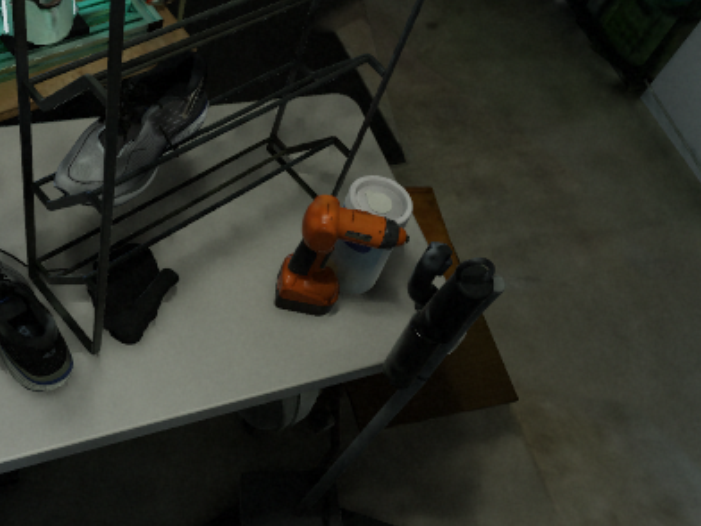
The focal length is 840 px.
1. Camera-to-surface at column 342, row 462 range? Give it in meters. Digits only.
1.77
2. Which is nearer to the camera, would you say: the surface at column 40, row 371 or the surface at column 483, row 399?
surface at column 40, row 371
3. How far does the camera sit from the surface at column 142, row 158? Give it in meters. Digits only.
1.16
